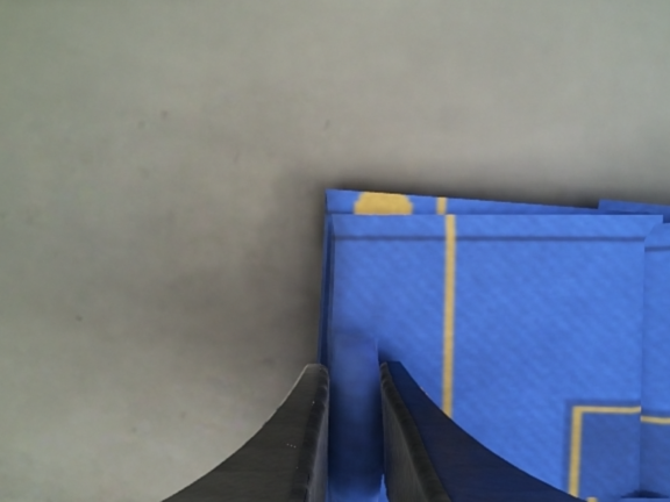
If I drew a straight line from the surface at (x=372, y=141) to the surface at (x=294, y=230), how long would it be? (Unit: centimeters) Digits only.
3.4

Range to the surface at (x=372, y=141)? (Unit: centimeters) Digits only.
13.1

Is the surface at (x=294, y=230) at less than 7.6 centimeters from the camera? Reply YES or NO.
NO.

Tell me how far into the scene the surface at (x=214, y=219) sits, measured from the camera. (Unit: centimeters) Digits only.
13.3

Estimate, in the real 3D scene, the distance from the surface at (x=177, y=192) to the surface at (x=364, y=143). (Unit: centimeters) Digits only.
5.5

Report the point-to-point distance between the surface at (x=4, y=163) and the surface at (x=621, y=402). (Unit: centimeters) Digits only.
17.7

